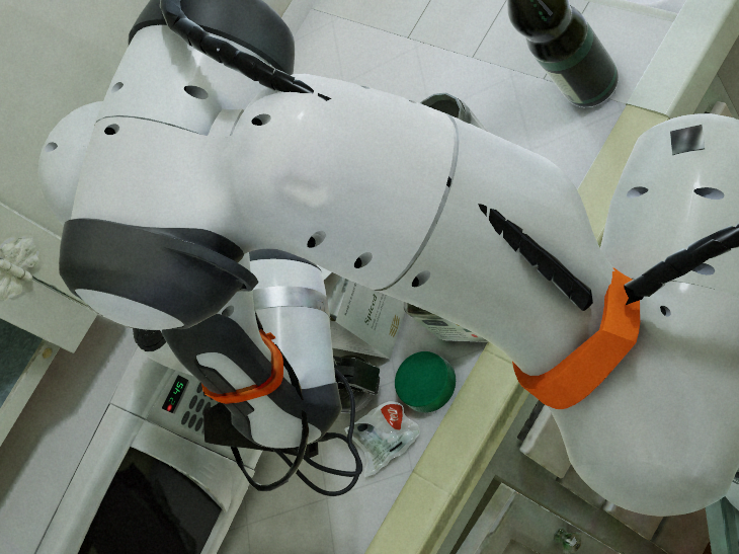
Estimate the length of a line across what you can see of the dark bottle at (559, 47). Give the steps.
Real size: about 6.6 cm
Opposite edges: (538, 62), (591, 26)
Apparent size = sqrt((591 - 538)^2 + (62 - 26)^2) = 64 px
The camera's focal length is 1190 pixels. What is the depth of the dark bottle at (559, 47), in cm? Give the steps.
Distance = focal length * real size / apparent size = 1190 * 6.6 / 64 = 122.7 cm
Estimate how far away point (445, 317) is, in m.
0.698
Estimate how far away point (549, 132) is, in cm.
137.7
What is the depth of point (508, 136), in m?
1.406
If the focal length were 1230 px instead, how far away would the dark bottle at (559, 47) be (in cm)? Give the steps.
Distance = focal length * real size / apparent size = 1230 * 6.6 / 64 = 126.8 cm
